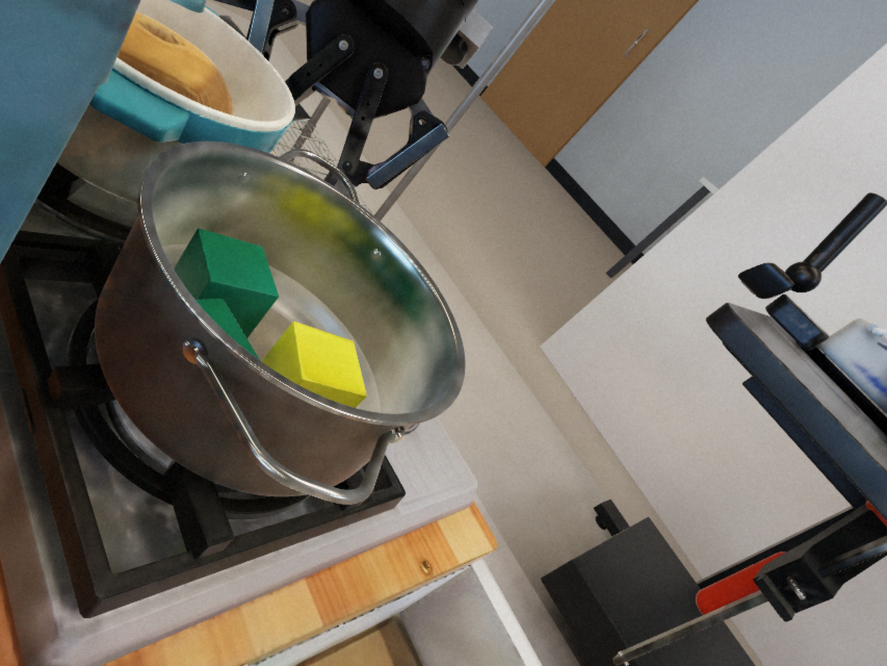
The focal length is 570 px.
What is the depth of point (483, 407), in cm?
156.4
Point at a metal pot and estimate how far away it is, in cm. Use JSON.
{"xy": [159, 326], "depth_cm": 15.8}
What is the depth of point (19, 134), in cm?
9.9
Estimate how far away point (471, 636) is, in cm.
31.0
